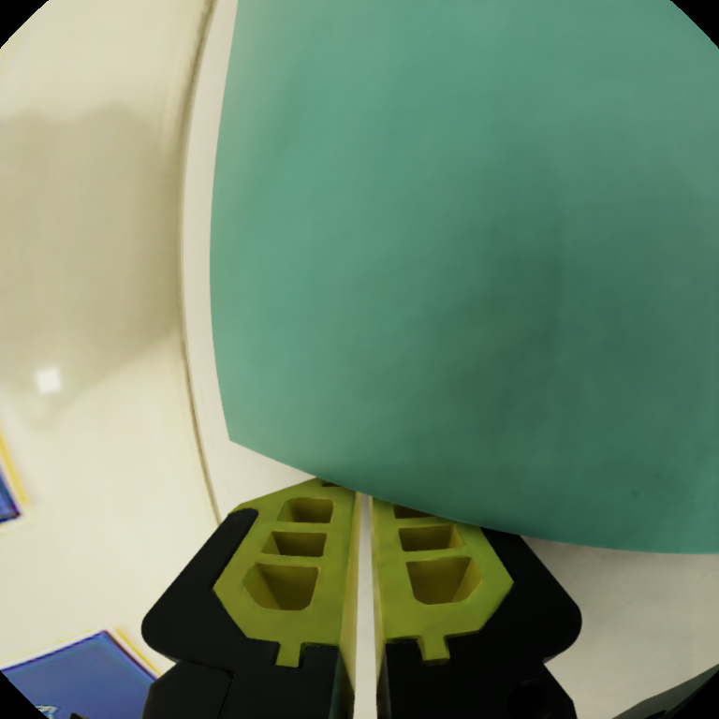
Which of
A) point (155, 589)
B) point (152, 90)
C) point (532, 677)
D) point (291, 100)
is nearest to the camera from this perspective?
point (532, 677)

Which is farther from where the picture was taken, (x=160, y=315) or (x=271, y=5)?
(x=160, y=315)

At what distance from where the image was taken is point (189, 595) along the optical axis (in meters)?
0.03

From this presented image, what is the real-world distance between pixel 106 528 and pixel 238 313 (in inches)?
7.38

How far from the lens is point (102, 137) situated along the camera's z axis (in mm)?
105

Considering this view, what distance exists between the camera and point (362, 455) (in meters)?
0.07

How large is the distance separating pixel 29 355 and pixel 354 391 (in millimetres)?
169

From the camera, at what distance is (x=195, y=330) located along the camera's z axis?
0.15m

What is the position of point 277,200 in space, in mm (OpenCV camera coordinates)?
(-20, -38, 70)

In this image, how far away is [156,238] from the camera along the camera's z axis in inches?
5.90

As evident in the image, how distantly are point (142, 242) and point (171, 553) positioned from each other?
8.49 inches

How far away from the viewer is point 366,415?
0.06 metres

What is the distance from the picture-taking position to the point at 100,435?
14.3 centimetres

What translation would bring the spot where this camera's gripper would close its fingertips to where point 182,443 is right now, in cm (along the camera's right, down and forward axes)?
(-11.8, 2.1, 9.5)

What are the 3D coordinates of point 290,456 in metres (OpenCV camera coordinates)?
(-0.018, 0.025, 0.081)

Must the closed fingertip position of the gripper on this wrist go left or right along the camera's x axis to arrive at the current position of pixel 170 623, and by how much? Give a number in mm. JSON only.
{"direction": "left", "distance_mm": 25}

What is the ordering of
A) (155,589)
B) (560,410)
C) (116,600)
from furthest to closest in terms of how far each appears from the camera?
1. (155,589)
2. (116,600)
3. (560,410)

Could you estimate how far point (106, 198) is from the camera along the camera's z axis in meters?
0.12

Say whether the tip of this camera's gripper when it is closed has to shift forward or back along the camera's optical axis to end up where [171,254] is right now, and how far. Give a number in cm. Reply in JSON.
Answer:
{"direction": "forward", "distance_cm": 6.6}

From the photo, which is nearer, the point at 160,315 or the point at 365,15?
the point at 365,15

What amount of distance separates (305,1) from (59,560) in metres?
0.30

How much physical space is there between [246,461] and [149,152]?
176 millimetres

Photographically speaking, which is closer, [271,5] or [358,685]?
[271,5]

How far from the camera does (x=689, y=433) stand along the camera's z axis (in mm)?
28

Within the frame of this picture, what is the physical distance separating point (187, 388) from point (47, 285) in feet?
0.35

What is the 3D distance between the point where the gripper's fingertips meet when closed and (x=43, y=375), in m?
0.17

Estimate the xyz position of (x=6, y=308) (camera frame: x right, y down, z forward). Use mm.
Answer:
(-170, -24, 89)
